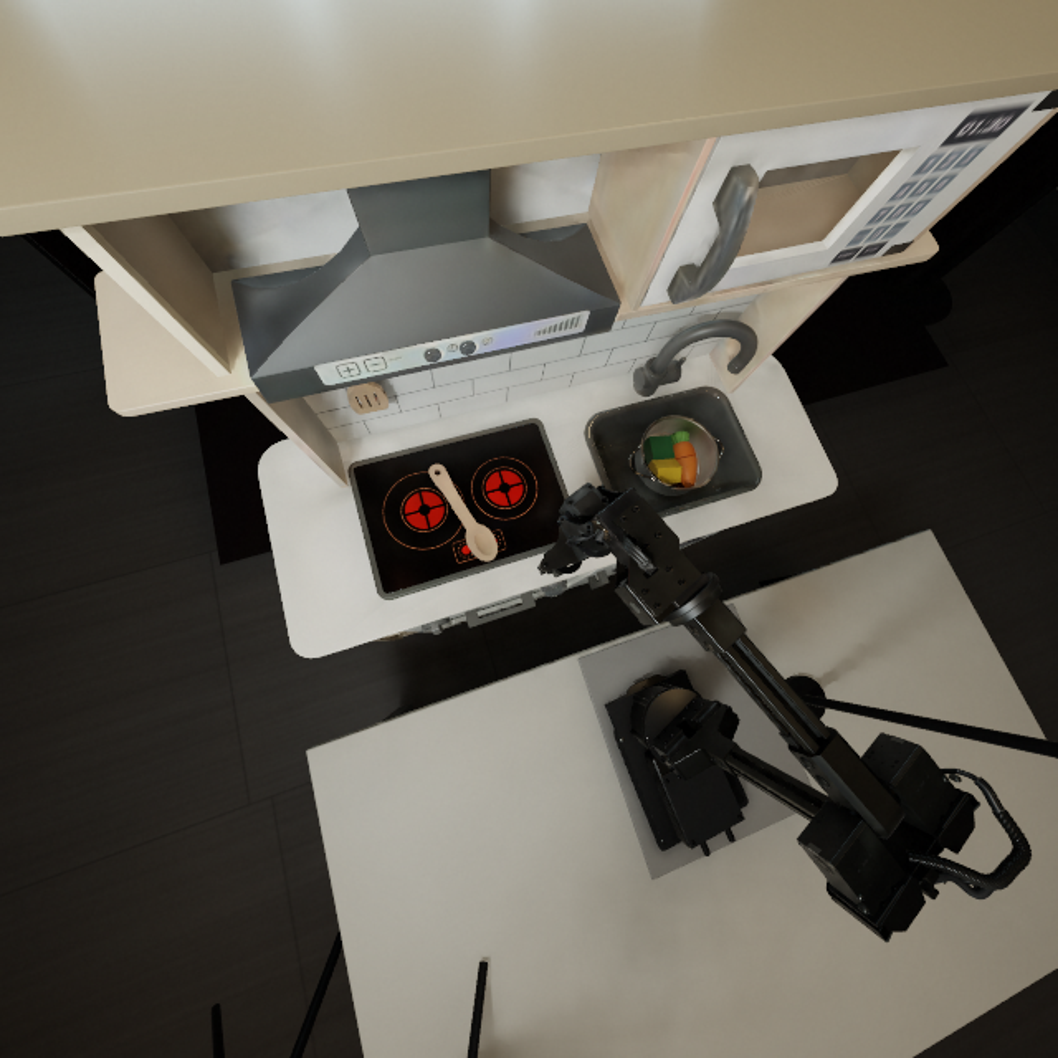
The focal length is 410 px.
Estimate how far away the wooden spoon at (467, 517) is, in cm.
56.0
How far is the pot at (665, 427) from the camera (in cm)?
63.3
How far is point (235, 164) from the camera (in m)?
0.17
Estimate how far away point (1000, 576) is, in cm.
124.2
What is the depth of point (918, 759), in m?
0.27
